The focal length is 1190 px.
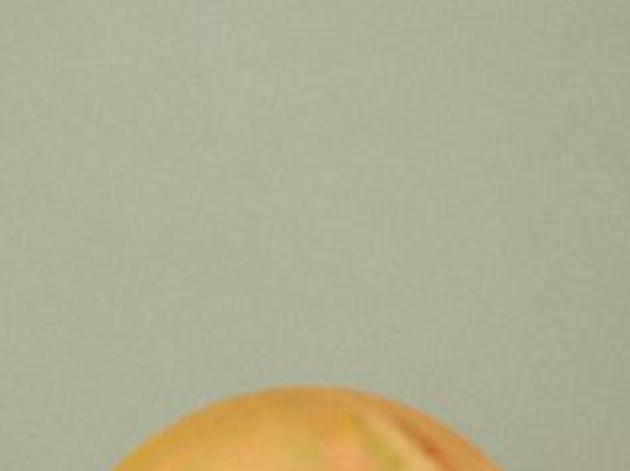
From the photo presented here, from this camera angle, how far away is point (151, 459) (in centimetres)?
19.9

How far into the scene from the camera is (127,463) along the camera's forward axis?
0.664ft

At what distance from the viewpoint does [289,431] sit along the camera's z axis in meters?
0.197

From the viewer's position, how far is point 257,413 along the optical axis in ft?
0.663

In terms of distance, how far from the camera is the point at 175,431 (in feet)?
0.668

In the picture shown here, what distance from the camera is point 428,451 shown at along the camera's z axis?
0.198 metres

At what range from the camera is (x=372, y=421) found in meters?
0.201

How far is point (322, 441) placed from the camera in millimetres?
195
